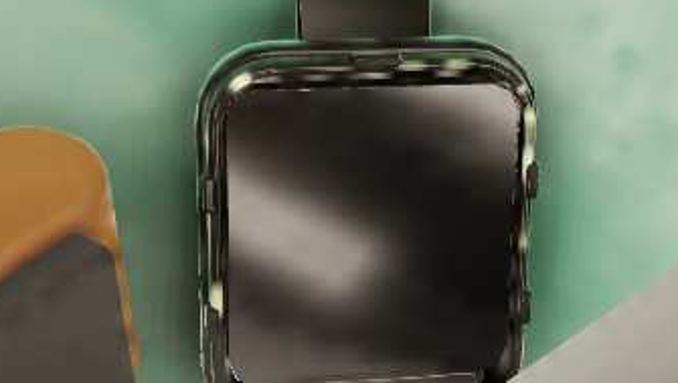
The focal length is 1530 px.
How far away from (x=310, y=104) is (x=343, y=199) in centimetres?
1.1

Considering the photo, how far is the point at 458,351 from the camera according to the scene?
0.160 m

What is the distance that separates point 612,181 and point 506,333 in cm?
2.2

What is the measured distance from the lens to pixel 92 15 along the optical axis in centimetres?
15.3

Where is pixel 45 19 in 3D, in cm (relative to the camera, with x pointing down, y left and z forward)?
(-1.7, 2.9, 15.2)

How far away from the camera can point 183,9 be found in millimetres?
154

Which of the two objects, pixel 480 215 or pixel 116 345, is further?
pixel 480 215

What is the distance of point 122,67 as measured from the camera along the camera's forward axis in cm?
15.5

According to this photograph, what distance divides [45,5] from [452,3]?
4.1cm

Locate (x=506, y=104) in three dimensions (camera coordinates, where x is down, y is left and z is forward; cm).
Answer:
(-0.9, -1.7, 15.1)

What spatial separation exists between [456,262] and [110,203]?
0.042 meters

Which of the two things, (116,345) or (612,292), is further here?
(612,292)

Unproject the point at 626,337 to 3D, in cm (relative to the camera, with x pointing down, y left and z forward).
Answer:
(0.3, -0.6, 3.4)

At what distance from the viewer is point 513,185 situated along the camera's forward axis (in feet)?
0.507

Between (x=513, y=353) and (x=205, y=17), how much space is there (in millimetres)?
47

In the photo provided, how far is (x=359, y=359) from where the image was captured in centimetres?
15.8

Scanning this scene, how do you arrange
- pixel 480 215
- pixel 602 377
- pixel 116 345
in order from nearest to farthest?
1. pixel 602 377
2. pixel 116 345
3. pixel 480 215

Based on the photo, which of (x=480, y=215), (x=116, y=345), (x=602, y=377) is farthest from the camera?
(x=480, y=215)

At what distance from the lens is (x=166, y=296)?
16.4cm

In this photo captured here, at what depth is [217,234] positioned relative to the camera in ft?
0.495

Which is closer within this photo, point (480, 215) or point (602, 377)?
point (602, 377)

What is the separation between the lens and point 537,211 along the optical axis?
16.7cm
